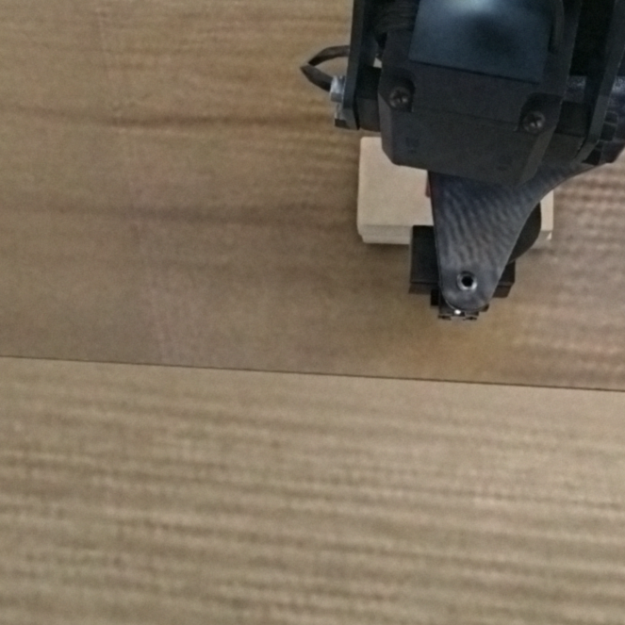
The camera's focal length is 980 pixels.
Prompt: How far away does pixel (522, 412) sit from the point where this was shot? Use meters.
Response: 0.190

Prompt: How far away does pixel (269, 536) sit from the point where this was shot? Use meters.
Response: 0.190

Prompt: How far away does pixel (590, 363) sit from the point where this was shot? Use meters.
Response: 0.318

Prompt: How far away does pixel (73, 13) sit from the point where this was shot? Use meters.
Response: 0.352

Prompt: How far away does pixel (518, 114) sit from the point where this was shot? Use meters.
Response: 0.152

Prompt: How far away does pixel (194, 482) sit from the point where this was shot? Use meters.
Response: 0.193

